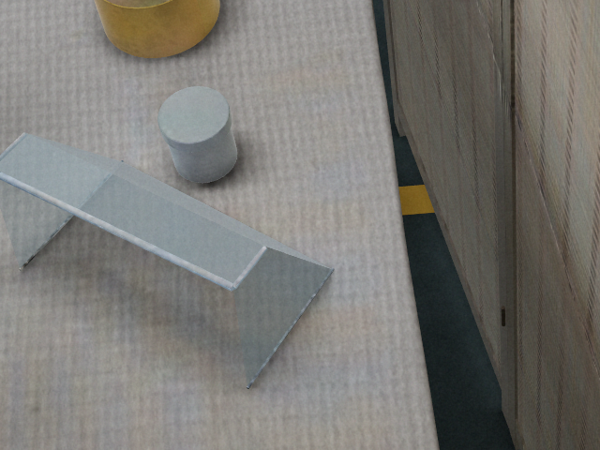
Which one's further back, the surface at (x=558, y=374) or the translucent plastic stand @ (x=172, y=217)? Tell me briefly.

The surface at (x=558, y=374), by depth.

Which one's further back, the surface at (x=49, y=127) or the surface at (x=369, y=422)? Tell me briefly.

The surface at (x=49, y=127), by depth.

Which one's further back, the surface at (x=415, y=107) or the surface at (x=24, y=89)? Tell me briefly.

The surface at (x=415, y=107), by depth.

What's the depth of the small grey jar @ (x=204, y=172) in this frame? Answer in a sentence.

The depth is 108.9cm.

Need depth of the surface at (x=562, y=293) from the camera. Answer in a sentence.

Its depth is about 123.9cm.

